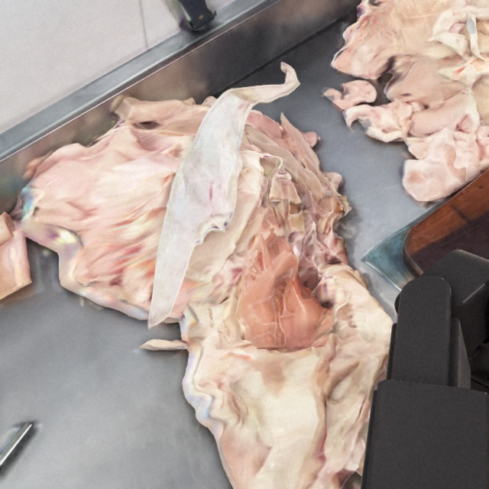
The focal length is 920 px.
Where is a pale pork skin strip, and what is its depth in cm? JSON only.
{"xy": [211, 147], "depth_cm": 104.8}
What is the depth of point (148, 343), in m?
1.053
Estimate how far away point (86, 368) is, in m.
1.059
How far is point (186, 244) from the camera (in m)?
0.991
